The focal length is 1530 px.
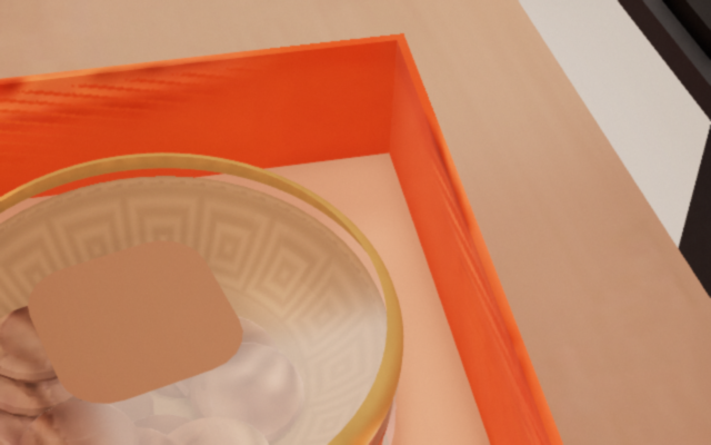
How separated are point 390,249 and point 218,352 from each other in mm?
80

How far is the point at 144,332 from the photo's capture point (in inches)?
13.31

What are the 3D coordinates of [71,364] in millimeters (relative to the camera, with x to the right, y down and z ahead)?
(-62, 31, 331)

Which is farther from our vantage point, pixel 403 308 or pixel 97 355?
pixel 403 308

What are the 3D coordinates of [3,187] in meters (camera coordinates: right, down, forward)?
(-0.093, -0.009, 0.405)

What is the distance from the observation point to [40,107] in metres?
0.389

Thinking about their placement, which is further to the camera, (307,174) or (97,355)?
(307,174)

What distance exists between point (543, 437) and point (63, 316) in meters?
0.110

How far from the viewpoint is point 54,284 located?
0.347 metres

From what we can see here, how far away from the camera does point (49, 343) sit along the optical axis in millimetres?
335

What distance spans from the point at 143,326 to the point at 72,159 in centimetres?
8.1

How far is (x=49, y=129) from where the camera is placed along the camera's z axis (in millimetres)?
395

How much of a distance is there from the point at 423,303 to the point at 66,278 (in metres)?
0.093

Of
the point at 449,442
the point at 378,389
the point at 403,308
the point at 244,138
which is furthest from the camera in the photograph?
the point at 244,138

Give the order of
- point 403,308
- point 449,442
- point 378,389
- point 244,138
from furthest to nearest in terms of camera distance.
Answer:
point 244,138 > point 403,308 > point 449,442 > point 378,389

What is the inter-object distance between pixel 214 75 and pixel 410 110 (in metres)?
0.051

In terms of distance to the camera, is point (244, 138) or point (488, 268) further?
point (244, 138)

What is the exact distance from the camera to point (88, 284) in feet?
1.140

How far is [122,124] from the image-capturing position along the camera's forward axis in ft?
1.309

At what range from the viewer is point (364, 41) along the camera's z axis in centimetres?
39.9

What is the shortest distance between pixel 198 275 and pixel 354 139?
8.7 centimetres

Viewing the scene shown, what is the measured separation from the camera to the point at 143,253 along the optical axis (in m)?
0.355

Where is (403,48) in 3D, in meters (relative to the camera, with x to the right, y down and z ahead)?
(0.013, -0.045, 0.397)
